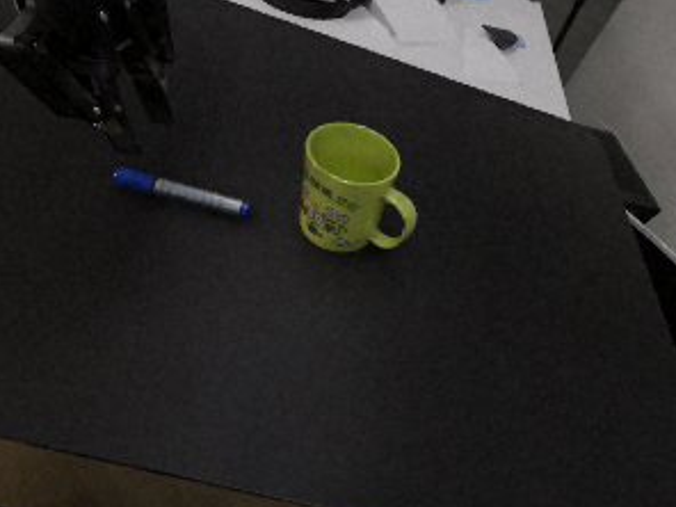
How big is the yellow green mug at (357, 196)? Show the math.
True size ≈ 12.0 cm
Opposite edges: (357, 126), (357, 248)
Size in pixels = 248 - 126 = 122 px
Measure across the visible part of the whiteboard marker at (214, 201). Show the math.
True size ≈ 9.6 cm
Opposite edges: (151, 184), (250, 211)
Size in pixels = sqrt((250 - 151)^2 + (211 - 184)^2) = 103 px
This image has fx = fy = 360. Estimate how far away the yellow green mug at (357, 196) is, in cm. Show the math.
Depth = focal length * true size / size in pixels = 360 * 12.0 / 122 = 35.4 cm
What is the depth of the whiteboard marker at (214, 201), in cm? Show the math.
Depth = focal length * true size / size in pixels = 360 * 9.6 / 103 = 33.6 cm
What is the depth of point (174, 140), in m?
0.411
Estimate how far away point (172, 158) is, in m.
0.394
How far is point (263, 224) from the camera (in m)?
0.373
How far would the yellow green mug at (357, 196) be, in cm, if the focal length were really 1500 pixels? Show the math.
Depth = focal length * true size / size in pixels = 1500 * 12.0 / 122 = 147.5 cm
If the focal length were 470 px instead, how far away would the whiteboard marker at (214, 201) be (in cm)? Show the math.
Depth = focal length * true size / size in pixels = 470 * 9.6 / 103 = 43.8 cm
